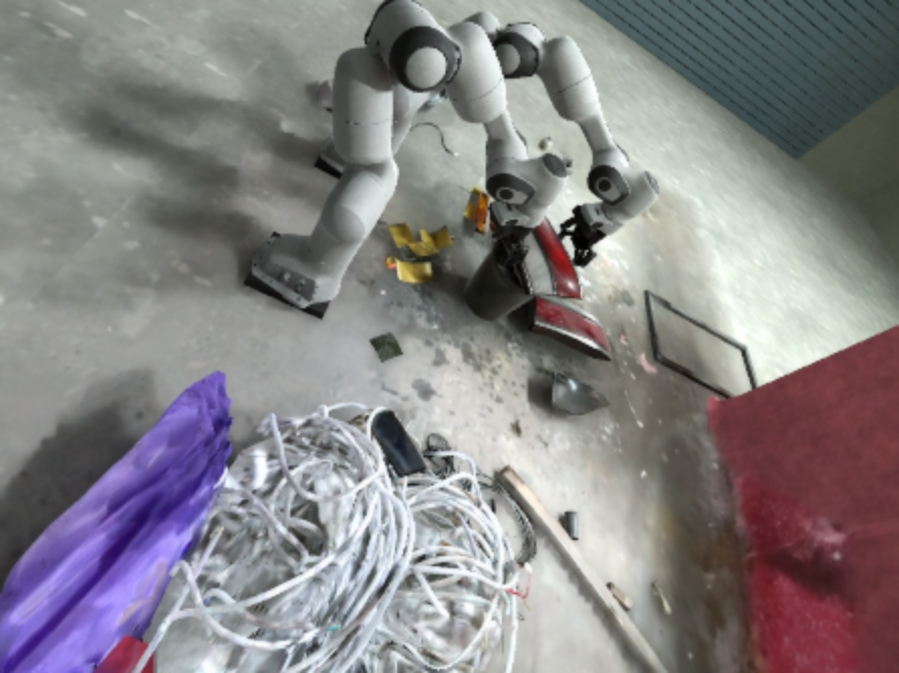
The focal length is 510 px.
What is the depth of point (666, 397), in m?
1.791
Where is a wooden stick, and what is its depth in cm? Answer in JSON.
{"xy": [629, 633], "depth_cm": 116.9}
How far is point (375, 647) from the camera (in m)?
0.831
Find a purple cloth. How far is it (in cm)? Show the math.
Pixel: (57, 591)
Edges: (72, 503), (163, 594)
Size in the image = √((163 - 72)² + (594 - 503)²) = 129 px
Actual size ≈ 18.9 cm
Depth = focal length · actual size / size in the image = 510 · 18.9 / 129 = 74.7 cm
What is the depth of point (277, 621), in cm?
75.0
